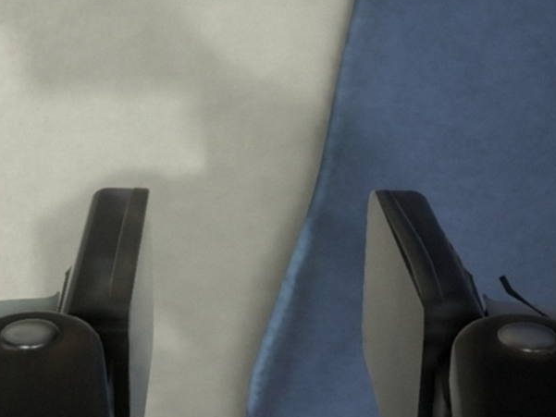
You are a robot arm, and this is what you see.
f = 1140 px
The surface at (100, 377) sits 8.9 centimetres from the camera.
Of the surface at (408, 14) and the surface at (316, 340), nearest the camera position is the surface at (408, 14).
Of the surface at (348, 409) and the surface at (117, 275), nearest the camera position is the surface at (117, 275).
The range from the camera to the surface at (518, 64) is 22.9 centimetres.
The surface at (404, 349) lies at roughly 11.5 centimetres from the camera.
The 3D distance between the surface at (518, 64) and the surface at (117, 275) comes to 13.9 centimetres.
